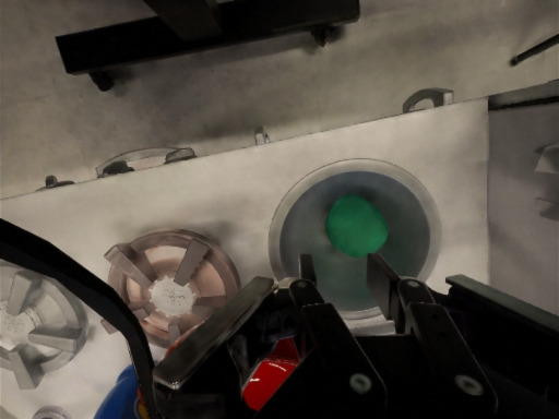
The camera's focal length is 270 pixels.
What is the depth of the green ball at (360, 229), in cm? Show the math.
Actual span: about 6.2 cm
Edge pixels: (329, 209), (383, 245)
Span in pixels = sqrt((383 - 329)^2 + (245 - 209)^2) = 65 px
Depth = focal length * actual span / span in pixels = 270 * 6.2 / 65 = 25.8 cm
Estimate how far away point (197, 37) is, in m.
0.520
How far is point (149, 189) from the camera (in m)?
0.248
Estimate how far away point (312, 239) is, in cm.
31.8
